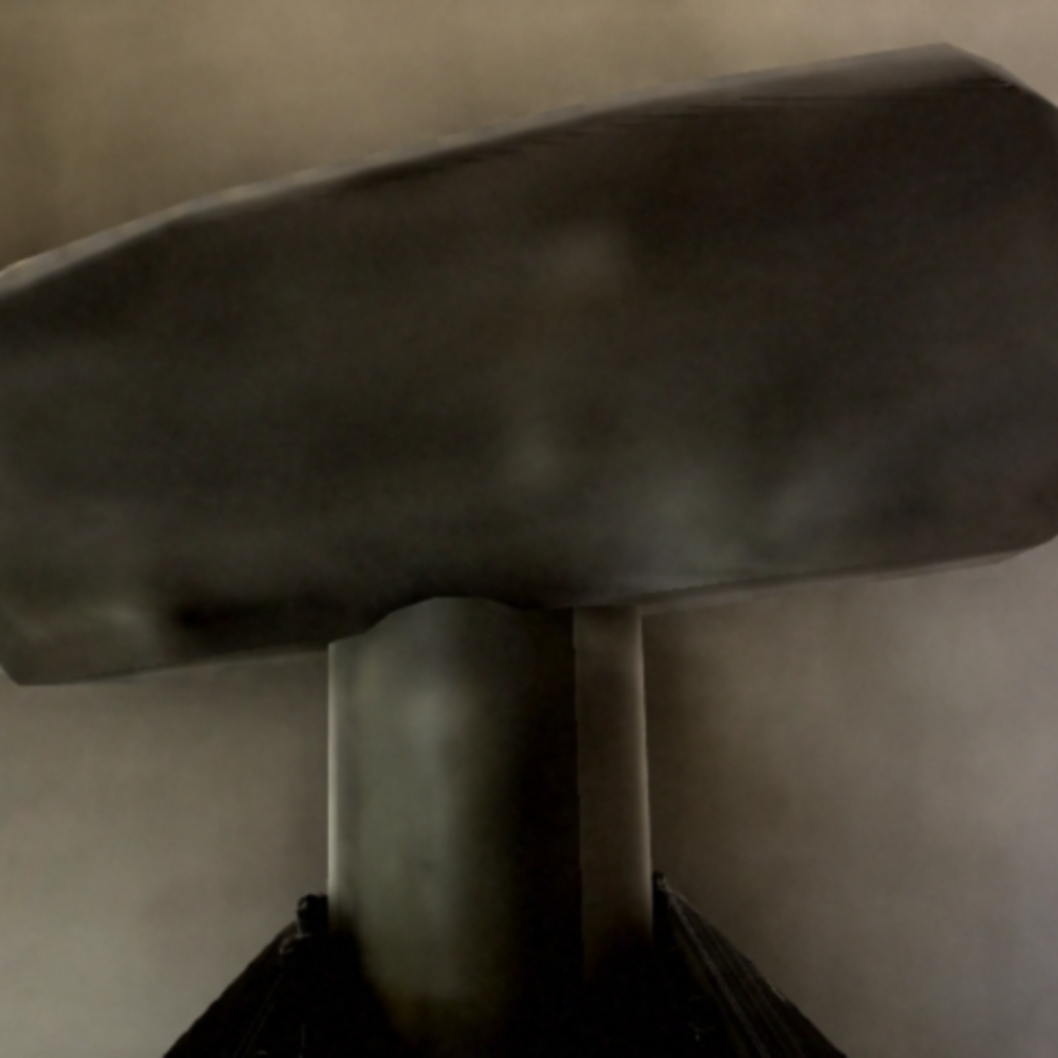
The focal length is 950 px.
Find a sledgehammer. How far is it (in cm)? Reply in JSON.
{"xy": [583, 292], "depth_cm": 6.9}
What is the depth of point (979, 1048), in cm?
11.2
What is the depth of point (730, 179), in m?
0.067
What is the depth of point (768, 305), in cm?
6.6
